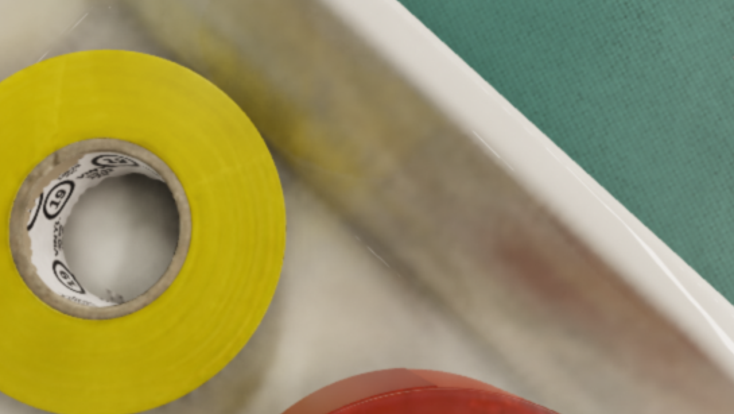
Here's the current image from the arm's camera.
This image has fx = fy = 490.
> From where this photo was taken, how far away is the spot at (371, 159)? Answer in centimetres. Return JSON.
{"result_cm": 10.2}
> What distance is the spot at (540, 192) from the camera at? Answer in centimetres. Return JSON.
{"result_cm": 8.6}
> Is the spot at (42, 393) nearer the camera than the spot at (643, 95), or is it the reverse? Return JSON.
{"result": "spot at (42, 393)"}
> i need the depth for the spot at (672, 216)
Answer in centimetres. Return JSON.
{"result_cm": 13.8}
